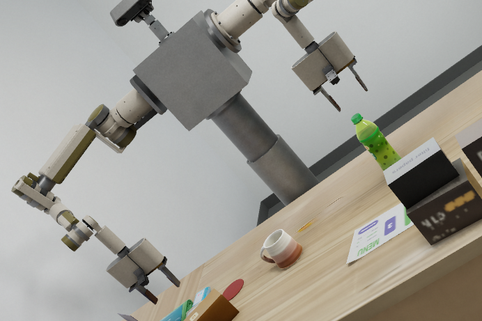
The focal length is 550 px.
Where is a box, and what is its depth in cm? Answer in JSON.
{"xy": [428, 168], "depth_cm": 115.1}
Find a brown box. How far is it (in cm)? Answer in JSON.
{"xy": [215, 312], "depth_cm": 154.6}
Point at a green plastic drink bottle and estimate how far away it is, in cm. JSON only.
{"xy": [373, 138], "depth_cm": 152.9}
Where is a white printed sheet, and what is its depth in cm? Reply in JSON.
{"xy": [386, 225], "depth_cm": 140.0}
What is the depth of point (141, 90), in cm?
183.1
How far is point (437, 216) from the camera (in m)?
1.173
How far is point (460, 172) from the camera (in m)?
1.166
